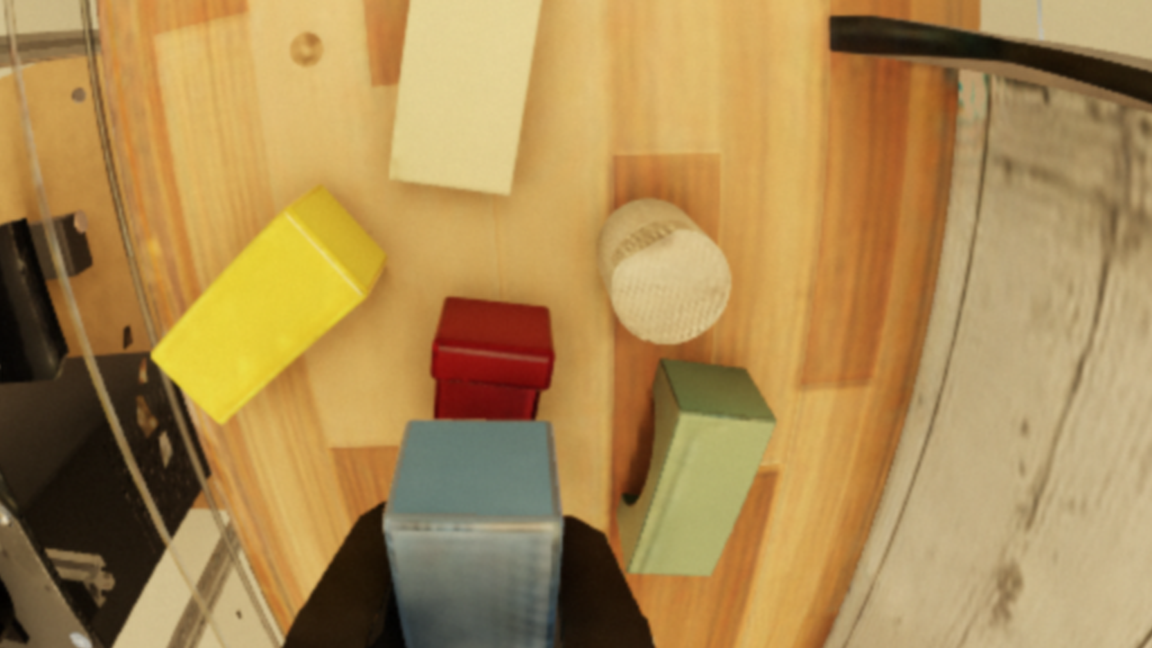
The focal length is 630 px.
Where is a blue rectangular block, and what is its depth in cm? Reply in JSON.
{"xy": [487, 505], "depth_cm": 9.6}
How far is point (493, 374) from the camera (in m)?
0.149
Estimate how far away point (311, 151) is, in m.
0.154
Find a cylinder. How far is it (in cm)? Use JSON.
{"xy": [651, 280], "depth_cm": 13.8}
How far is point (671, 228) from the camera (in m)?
0.134
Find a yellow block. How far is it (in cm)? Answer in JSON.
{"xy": [302, 239], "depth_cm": 13.5}
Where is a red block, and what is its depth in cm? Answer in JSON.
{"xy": [473, 336], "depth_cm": 15.0}
